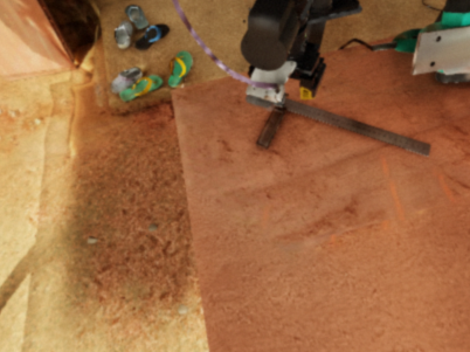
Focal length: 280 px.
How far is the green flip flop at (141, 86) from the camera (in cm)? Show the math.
Physical size: about 23.6 cm
Endpoints: (120, 96), (161, 78)
Size in the image = sqrt((161 - 120)^2 + (96 - 78)^2) = 45 px
Depth = focal length * physical size / size in the image = 280 * 23.6 / 45 = 146.8 cm
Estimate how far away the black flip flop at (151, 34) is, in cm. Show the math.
Physical size: about 22.5 cm
Endpoints: (135, 47), (166, 24)
Size in the image = sqrt((166 - 135)^2 + (47 - 24)^2) = 39 px
Depth = focal length * physical size / size in the image = 280 * 22.5 / 39 = 161.5 cm
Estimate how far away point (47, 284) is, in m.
1.122
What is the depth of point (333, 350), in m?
0.367
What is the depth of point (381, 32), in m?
1.525
